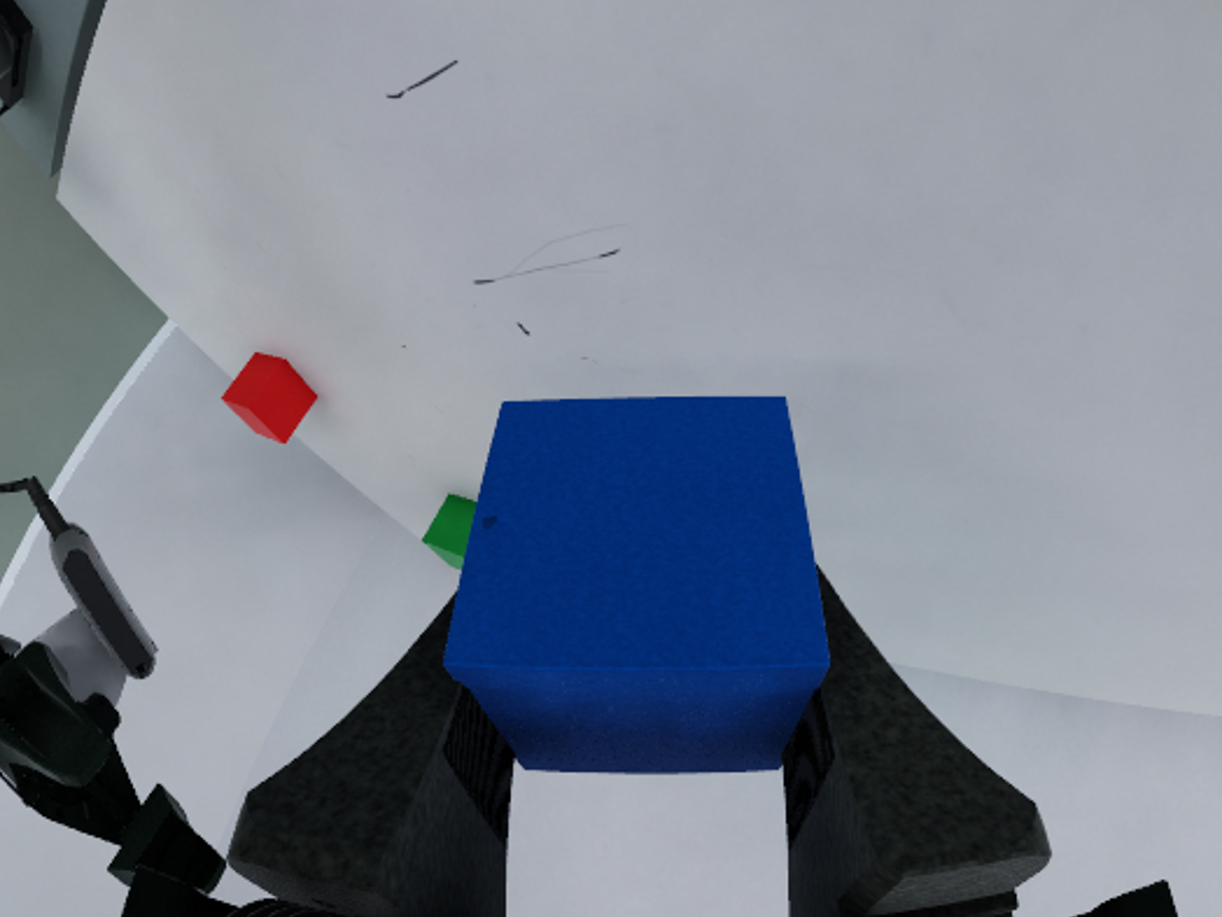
Input: What would you say the width of the blue cube seen at column 630, row 549 is (m)?
Output: 0.049 meters
Input: If I'm looking through this camera, how far away is the blue cube seen at column 630, row 549 (m)?
Output: 0.088 meters
